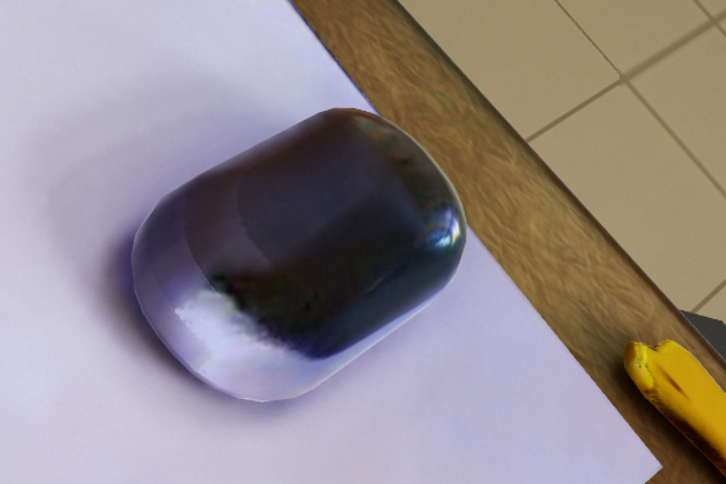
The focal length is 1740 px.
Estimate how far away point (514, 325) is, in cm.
51.0
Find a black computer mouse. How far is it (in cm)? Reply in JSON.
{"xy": [265, 264], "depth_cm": 42.2}
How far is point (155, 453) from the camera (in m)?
0.41
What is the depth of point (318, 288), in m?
0.43
